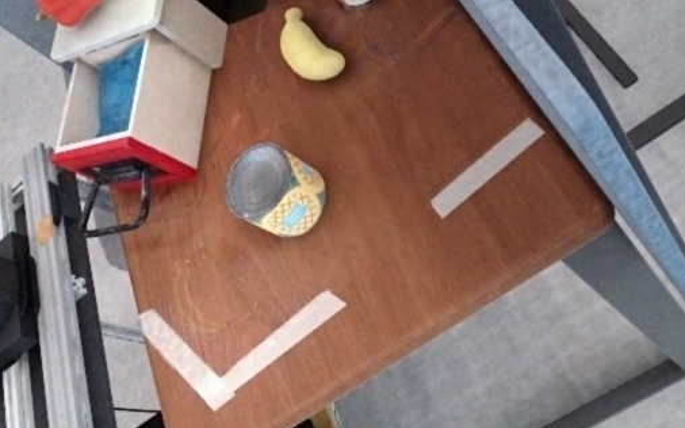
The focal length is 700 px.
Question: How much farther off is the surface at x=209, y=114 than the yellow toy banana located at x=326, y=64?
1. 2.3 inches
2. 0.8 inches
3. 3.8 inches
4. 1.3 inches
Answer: 3. 3.8 inches

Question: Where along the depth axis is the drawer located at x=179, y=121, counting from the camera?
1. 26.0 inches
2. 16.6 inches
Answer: 1. 26.0 inches

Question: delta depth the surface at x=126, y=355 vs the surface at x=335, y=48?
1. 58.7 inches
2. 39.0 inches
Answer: 2. 39.0 inches

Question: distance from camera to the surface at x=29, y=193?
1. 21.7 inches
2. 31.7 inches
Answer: 2. 31.7 inches

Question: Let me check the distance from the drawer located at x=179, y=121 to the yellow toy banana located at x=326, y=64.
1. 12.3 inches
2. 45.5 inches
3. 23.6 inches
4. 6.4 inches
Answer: 4. 6.4 inches

